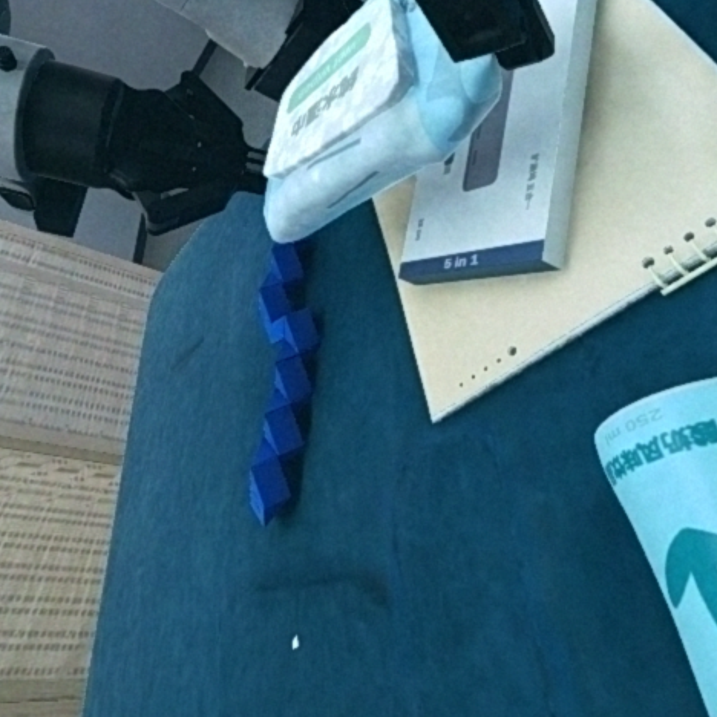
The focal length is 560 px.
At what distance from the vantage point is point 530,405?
0.306 meters

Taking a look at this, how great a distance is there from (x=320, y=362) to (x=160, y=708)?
365 mm

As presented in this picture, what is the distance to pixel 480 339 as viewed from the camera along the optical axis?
0.333 m

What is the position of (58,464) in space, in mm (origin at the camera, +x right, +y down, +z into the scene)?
(-632, 219, 1161)

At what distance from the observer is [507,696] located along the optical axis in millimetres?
284

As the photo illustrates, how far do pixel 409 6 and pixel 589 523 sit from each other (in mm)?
256

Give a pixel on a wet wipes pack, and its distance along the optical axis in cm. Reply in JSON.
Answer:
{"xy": [365, 106], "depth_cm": 25.6}

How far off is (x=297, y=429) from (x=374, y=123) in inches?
10.59

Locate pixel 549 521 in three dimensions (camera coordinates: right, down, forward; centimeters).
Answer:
(8.7, 7.3, 28.5)

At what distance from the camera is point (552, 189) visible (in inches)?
11.56

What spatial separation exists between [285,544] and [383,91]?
13.45 inches

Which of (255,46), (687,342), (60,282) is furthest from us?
(60,282)

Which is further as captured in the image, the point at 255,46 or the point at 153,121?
the point at 255,46

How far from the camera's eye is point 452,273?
0.342 meters

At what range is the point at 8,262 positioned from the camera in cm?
122.8

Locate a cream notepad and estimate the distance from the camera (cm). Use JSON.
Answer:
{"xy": [642, 160], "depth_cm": 27.6}

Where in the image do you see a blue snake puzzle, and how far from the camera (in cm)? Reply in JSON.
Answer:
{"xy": [281, 423], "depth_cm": 45.3}

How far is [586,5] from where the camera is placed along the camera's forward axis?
0.312m

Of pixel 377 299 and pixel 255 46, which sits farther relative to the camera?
pixel 255 46

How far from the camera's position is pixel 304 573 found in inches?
16.76
